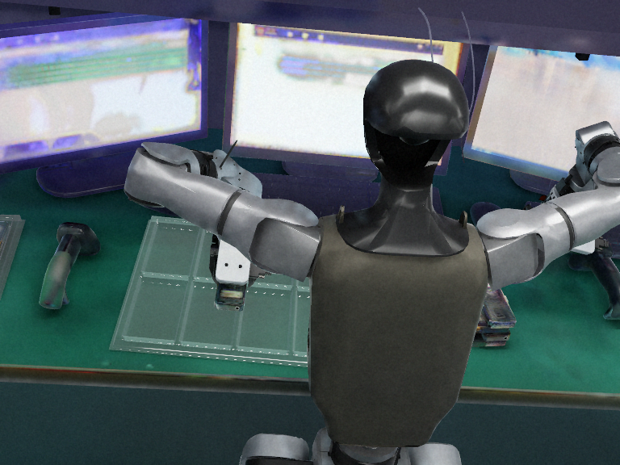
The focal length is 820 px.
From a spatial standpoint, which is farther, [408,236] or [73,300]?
[73,300]

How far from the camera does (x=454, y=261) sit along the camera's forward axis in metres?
0.926

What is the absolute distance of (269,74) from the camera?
4.905ft

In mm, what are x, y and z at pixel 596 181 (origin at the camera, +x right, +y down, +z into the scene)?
(369, -66, 1055)

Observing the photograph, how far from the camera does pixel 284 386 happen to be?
1.226m

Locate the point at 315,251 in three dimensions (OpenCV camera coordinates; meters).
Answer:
(0.006, 0.022, 0.945)

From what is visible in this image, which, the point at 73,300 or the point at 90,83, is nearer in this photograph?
the point at 73,300

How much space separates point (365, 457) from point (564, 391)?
0.371 m

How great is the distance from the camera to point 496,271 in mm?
967

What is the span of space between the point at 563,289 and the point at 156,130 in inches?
31.57

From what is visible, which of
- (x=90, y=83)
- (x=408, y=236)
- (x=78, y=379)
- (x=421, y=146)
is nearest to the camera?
(x=408, y=236)

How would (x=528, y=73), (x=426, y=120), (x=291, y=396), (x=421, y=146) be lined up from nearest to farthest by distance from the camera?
(x=426, y=120)
(x=421, y=146)
(x=528, y=73)
(x=291, y=396)

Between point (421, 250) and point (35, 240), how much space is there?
2.564 feet

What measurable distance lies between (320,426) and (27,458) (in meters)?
0.714

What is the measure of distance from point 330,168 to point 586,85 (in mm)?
507

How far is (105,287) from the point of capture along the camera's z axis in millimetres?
1340

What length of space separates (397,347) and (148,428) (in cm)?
123.7

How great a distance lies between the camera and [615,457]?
211.5 centimetres

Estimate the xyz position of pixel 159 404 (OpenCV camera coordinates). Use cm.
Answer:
(-38.6, 44.2, 210.0)

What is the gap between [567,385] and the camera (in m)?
1.269

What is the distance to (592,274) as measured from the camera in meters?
1.501

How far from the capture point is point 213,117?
1764mm

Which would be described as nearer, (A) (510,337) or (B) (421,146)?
(B) (421,146)
